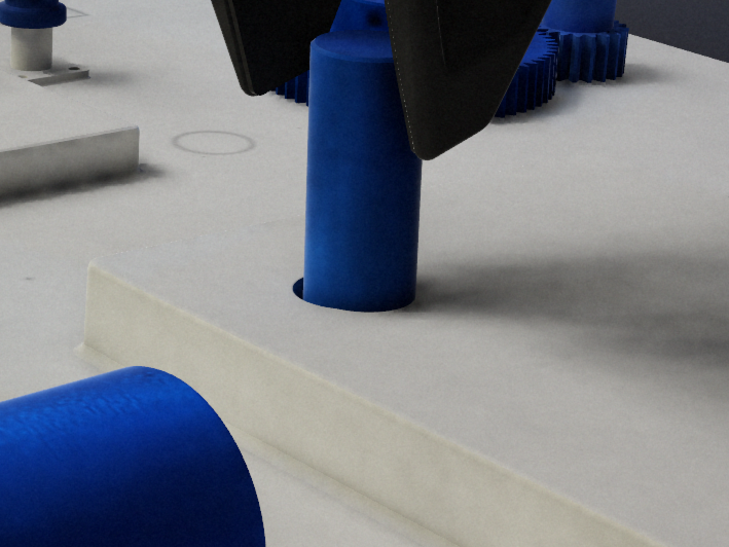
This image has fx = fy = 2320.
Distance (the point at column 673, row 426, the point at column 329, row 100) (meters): 0.064
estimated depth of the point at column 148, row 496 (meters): 0.227
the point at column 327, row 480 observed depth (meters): 0.294
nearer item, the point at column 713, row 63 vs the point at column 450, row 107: point at column 450, row 107
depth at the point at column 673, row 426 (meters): 0.283
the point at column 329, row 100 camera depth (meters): 0.307
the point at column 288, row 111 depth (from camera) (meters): 0.459
